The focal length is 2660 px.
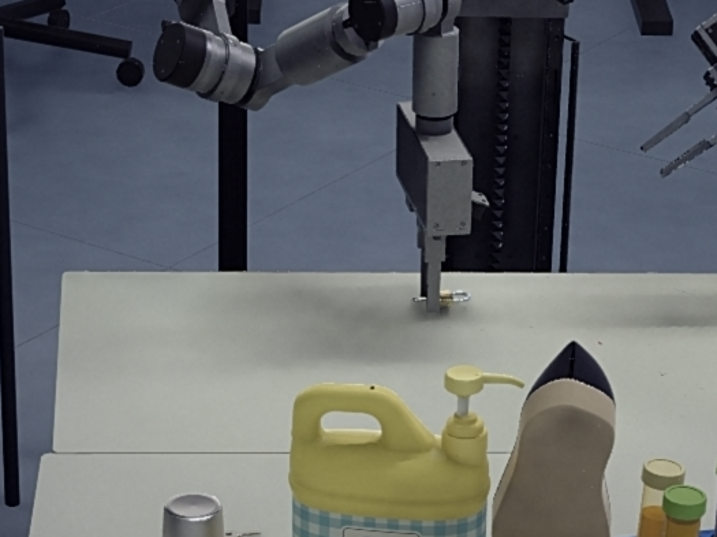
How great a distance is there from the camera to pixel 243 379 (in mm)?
2491

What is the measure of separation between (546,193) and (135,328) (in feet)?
2.509

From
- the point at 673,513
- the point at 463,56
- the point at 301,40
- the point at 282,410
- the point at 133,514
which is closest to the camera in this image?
the point at 673,513

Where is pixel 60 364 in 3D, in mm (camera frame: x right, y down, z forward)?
(-280, 90, 2513)

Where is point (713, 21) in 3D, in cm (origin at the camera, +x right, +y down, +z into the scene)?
(34.6, -24.1, 258.6)

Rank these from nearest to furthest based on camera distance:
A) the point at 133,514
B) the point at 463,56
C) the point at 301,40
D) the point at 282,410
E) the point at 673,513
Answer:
the point at 673,513 < the point at 133,514 < the point at 282,410 < the point at 301,40 < the point at 463,56

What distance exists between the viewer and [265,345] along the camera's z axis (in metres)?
2.561

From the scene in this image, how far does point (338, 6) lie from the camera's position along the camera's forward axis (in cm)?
256.9

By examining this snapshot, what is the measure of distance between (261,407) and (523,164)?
871 mm

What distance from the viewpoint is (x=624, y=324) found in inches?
103.17

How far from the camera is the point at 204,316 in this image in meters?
2.619

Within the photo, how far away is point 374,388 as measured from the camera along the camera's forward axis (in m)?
1.956

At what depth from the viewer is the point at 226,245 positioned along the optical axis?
3.696 meters

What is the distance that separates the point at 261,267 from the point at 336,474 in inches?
105.15

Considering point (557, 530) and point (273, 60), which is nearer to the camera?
point (557, 530)

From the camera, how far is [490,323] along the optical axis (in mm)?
2617

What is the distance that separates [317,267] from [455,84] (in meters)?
2.096

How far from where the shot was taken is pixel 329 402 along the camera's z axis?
195.5cm

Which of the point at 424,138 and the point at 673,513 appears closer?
the point at 673,513

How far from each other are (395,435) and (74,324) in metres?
0.711

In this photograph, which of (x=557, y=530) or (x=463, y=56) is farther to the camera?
(x=463, y=56)

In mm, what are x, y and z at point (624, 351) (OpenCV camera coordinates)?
(257, 80, 2562)

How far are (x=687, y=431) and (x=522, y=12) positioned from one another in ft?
2.639
